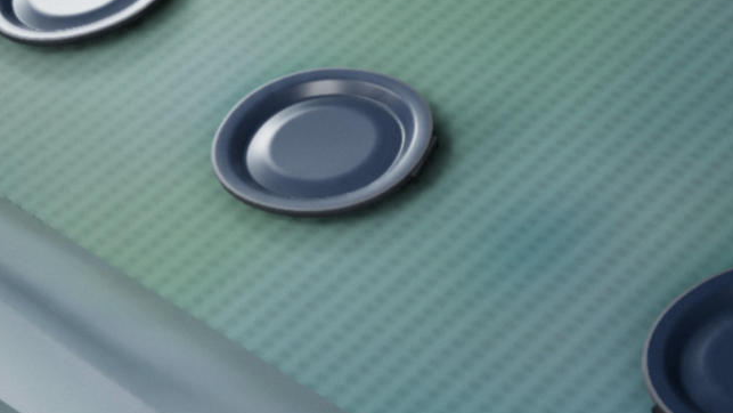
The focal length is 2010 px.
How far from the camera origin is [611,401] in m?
0.520

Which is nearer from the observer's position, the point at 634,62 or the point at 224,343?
the point at 224,343

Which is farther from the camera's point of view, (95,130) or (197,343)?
(95,130)

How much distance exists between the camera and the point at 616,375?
0.526 metres

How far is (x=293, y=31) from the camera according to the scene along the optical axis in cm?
65.7

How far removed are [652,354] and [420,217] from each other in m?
0.092

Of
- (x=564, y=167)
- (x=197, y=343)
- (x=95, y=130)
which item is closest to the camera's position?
(x=197, y=343)

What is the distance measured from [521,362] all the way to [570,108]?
0.341ft

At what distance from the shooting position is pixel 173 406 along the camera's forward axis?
526 mm

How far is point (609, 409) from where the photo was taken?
518 millimetres

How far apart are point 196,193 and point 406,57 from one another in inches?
3.29

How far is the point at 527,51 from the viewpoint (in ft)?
2.069

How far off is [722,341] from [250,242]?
0.470ft

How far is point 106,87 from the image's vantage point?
651 mm

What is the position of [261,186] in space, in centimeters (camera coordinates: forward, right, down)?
(59.9, -3.1, -0.6)

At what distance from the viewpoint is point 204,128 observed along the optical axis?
62.7 centimetres

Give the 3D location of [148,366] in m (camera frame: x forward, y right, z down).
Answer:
(0.540, -0.059, 0.043)

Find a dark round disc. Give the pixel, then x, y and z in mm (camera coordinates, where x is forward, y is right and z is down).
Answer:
[338,148], at (604, -9, -17)
